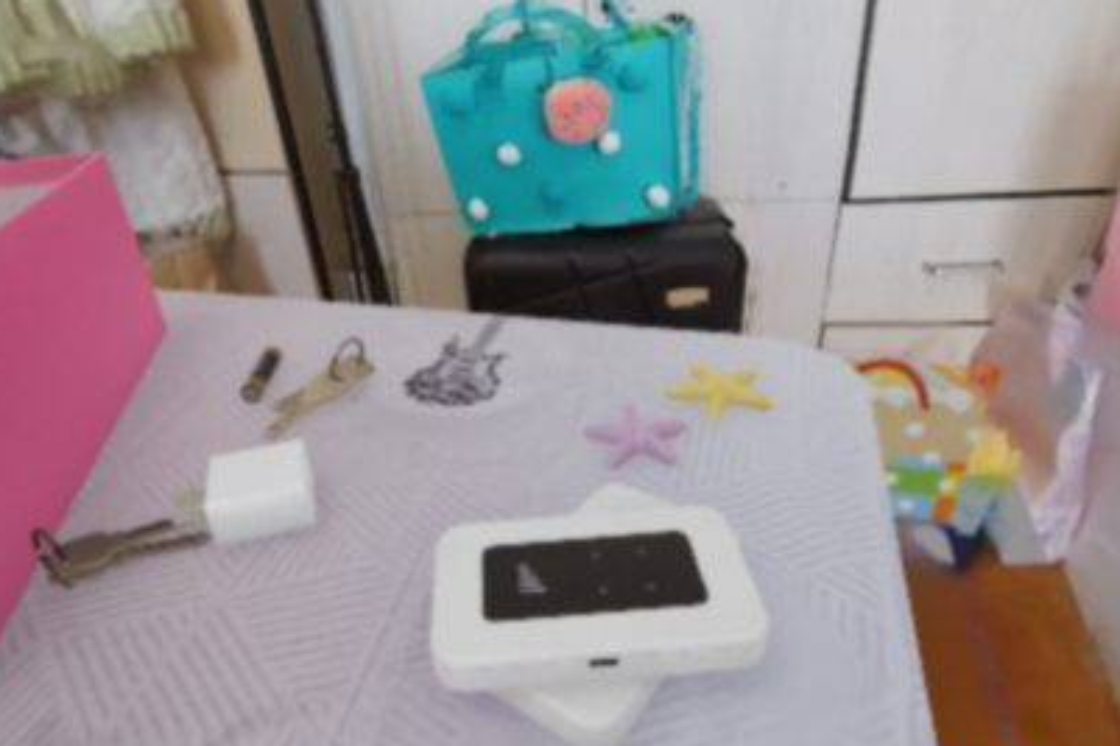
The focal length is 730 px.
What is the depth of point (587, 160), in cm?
85.3
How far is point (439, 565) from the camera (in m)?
0.231
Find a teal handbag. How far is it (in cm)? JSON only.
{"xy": [562, 96], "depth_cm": 81.5}
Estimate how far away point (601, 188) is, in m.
0.872
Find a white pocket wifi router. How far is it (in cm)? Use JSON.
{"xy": [484, 627], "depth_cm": 20.9}
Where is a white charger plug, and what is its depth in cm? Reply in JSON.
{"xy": [263, 490], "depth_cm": 28.0}
